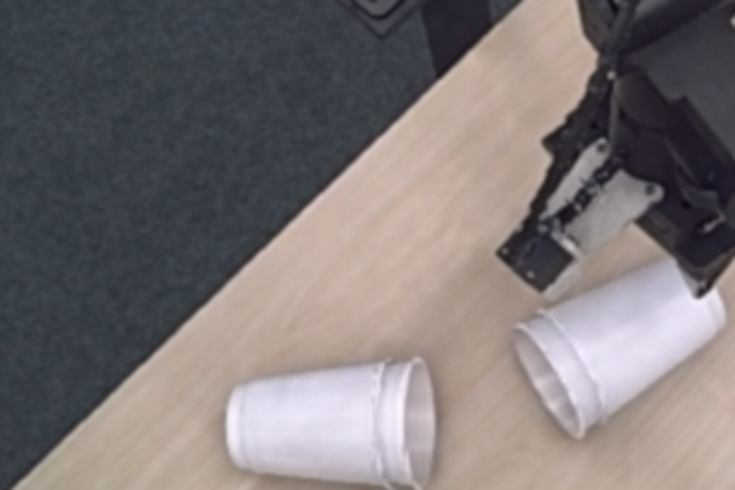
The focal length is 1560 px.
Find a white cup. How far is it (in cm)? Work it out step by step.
Location: (281, 423)
Endpoints: (313, 371), (313, 477)
Size in pixels = 477 - 371 = 106 px
Actual size ≈ 7.1 cm
Depth = focal length · actual size / size in pixels = 1560 · 7.1 / 106 = 104.5 cm
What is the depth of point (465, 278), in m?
1.143
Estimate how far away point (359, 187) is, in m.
1.176
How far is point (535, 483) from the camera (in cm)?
108.6
